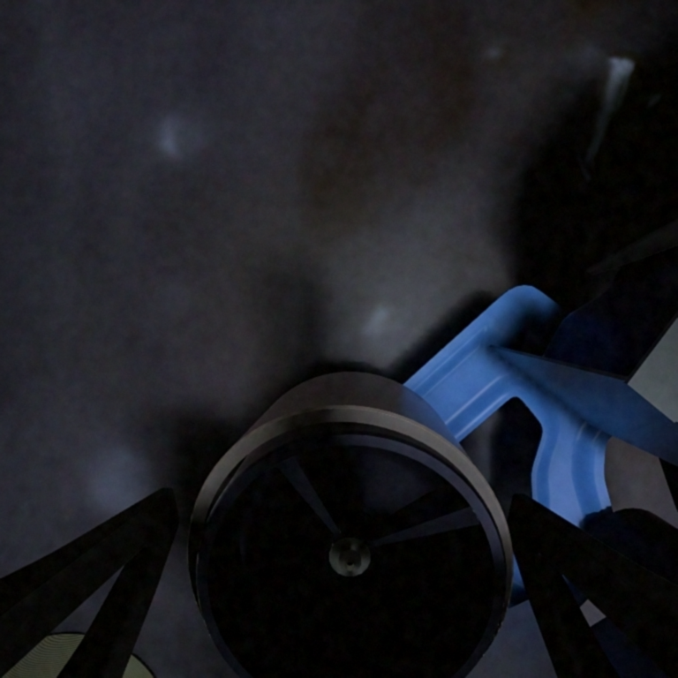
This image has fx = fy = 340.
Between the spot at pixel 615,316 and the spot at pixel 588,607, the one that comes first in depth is the spot at pixel 615,316.
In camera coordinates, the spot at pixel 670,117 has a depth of 157 mm.
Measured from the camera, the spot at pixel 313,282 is 165 mm away.
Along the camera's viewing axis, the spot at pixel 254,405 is 170 mm out.
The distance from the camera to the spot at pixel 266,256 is 164 mm.
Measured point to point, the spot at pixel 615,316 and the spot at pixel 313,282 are 115 mm apart.
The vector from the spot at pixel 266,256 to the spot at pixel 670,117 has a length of 196 mm.
